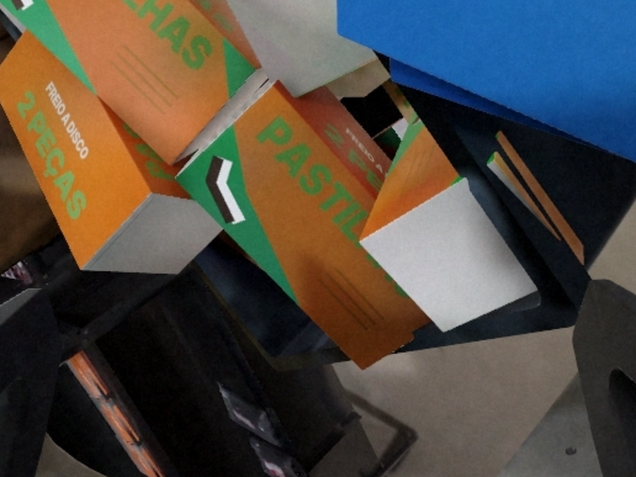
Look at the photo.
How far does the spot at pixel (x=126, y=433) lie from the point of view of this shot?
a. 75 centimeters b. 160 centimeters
b
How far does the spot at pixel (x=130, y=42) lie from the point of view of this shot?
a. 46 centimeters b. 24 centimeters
b
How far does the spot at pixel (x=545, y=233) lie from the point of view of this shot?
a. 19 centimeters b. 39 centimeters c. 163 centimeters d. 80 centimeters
a
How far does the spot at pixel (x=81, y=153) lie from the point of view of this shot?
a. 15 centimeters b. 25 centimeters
b
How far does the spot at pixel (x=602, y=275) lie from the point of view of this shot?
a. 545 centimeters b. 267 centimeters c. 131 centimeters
c
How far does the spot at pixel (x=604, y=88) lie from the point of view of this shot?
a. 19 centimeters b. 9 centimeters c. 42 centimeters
b
